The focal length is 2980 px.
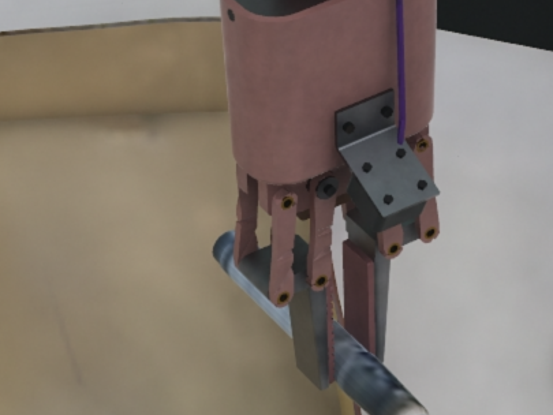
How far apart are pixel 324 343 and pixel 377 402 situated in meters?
0.033

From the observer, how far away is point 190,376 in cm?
139.9

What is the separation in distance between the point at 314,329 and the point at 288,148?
0.355 feet

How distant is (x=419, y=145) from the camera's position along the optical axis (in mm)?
1212

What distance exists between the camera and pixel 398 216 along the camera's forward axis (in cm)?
117.2

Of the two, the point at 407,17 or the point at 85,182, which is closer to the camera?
the point at 407,17

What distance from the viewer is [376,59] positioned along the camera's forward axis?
1.162 metres

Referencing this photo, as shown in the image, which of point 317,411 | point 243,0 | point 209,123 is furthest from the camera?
point 209,123

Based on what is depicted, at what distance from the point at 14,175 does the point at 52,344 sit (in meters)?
0.104

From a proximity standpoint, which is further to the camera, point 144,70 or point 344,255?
point 144,70

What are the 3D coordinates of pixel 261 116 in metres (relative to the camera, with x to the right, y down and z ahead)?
(-0.006, -0.035, 1.155)

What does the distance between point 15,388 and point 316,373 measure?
0.188 m

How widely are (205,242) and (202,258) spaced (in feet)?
0.033

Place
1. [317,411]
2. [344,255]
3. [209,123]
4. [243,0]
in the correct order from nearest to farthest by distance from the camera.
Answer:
1. [243,0]
2. [344,255]
3. [317,411]
4. [209,123]

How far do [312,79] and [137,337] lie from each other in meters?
0.296

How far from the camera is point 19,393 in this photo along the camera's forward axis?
1.386m

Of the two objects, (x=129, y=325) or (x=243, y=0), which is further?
(x=129, y=325)

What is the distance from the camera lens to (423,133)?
121.0 centimetres

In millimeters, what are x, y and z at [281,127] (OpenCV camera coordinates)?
(2, -31, 1157)

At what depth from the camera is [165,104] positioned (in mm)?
1492

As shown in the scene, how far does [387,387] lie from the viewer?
1.243 metres

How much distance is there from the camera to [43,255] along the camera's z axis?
1.436m

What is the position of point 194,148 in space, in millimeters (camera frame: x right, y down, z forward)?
(-41, -30, 1484)
